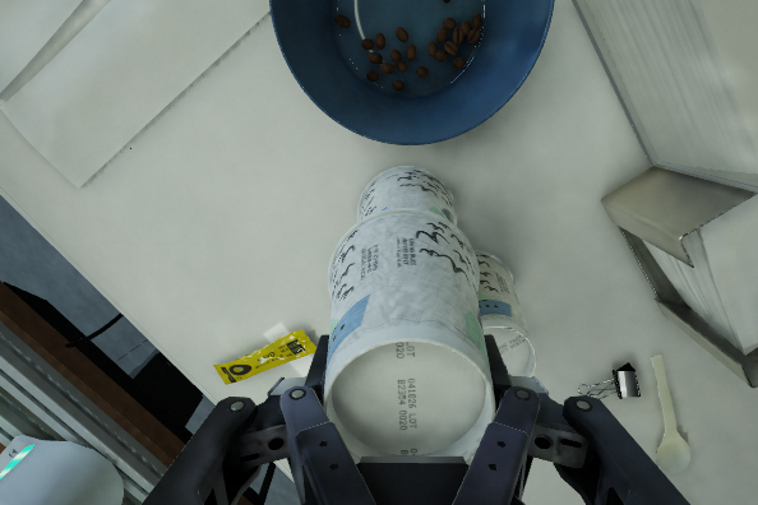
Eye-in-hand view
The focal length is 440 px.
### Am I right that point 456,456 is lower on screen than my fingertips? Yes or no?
yes

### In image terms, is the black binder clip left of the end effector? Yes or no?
no

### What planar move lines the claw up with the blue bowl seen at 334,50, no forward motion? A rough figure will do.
left by 5 centimeters, up by 14 centimeters

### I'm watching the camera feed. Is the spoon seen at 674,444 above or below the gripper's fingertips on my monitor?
below

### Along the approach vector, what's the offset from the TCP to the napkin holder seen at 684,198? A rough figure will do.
around 13 centimeters

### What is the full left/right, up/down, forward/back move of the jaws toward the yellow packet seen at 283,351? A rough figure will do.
left by 11 centimeters, down by 13 centimeters, forward by 19 centimeters

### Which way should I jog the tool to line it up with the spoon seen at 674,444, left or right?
right

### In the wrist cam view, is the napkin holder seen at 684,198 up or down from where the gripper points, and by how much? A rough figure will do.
up by 4 centimeters

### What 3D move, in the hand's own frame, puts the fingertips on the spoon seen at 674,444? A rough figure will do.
right by 29 centimeters, down by 24 centimeters, forward by 20 centimeters

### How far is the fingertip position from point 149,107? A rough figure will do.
around 30 centimeters

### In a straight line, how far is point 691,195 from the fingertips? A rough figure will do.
around 24 centimeters

